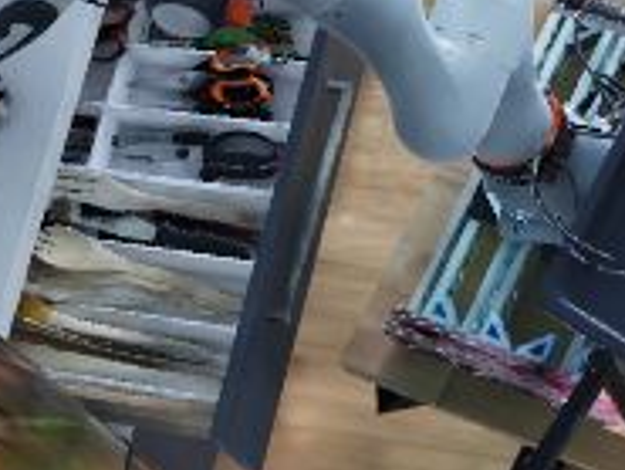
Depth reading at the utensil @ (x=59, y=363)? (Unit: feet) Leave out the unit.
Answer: 11.3
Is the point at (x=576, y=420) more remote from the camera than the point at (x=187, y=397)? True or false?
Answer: False.
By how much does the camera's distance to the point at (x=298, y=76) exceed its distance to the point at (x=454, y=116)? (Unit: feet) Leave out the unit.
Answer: 1.8
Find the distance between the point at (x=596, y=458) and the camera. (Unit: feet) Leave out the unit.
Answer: 10.6
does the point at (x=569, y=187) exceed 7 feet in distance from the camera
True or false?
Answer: True.
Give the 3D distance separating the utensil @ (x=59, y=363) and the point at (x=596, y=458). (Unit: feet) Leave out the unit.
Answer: 2.3
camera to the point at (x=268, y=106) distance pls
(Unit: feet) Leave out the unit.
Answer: 11.6
